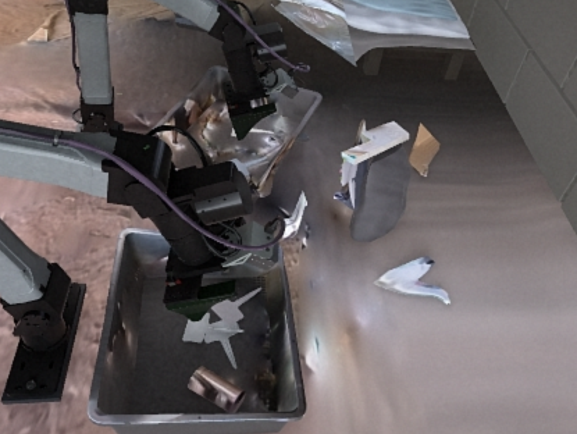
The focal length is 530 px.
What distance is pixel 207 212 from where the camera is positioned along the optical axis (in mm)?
669

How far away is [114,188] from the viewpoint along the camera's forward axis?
2.050 feet

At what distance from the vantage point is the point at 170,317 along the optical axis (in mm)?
967

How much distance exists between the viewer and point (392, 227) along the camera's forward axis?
3.832 ft

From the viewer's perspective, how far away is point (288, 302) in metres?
0.92

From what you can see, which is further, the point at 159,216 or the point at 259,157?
the point at 259,157

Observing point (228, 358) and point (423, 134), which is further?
point (423, 134)

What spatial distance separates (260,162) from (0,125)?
68.9 cm

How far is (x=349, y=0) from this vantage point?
4.896 ft

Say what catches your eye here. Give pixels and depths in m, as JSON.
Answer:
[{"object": "cylinder", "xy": [231, 397], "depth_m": 0.832}, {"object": "translucent plastic sheet", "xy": [326, 21], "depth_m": 1.415}, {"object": "cardboard sheet", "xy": [423, 149], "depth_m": 1.366}, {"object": "white v-shaped scrap", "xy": [410, 276], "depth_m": 1.079}, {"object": "white slab", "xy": [374, 146], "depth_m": 1.033}]

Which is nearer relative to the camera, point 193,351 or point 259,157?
point 193,351

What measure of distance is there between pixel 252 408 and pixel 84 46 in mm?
708

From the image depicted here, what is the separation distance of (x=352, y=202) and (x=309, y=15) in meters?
0.63

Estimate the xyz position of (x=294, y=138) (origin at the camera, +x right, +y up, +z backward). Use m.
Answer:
(0.013, 0.177, -1.204)

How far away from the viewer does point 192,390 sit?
0.86 meters

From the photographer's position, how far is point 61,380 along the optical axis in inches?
34.05

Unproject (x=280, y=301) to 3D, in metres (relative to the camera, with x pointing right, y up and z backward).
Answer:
(-0.014, -0.147, -0.942)

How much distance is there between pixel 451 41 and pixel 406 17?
14.4cm
